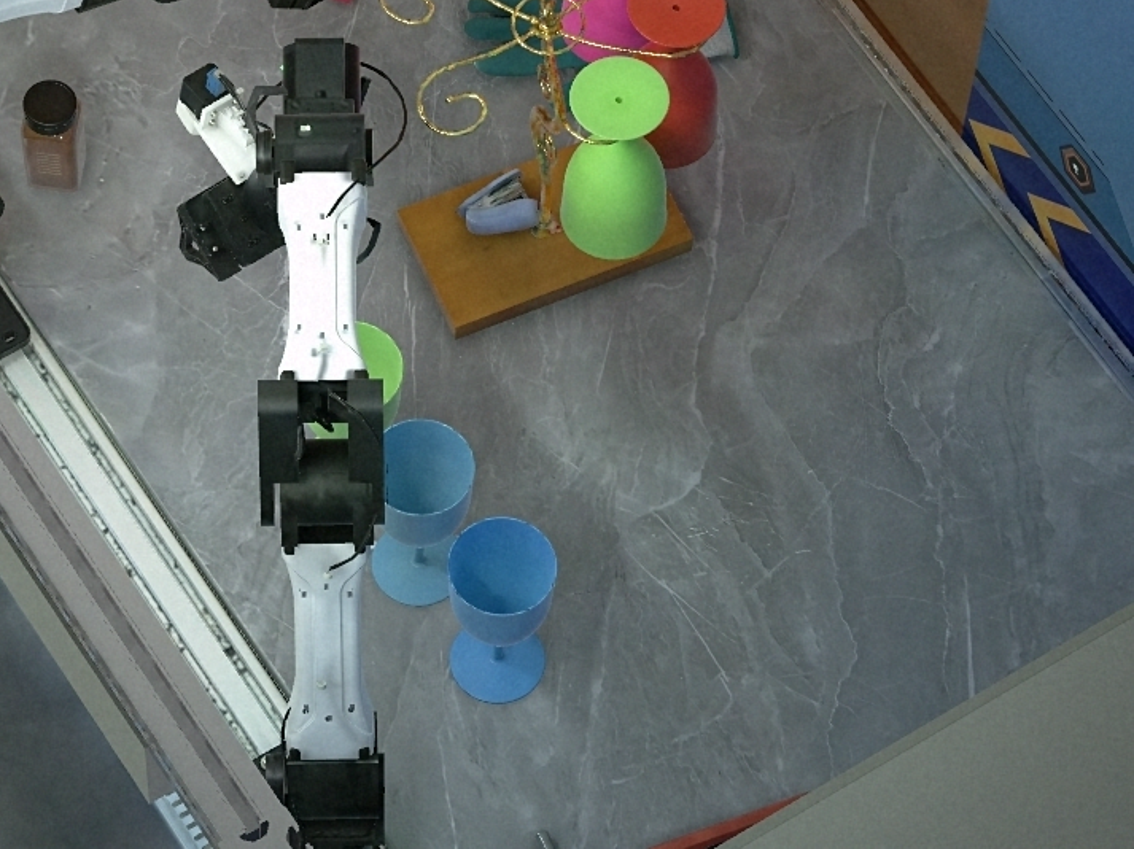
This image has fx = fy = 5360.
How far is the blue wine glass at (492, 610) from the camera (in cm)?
406.2
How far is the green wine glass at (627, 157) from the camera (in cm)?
412.8
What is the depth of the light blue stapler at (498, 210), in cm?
441.4
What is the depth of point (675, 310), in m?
4.325
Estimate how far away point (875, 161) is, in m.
4.396
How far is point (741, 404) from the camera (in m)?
4.282
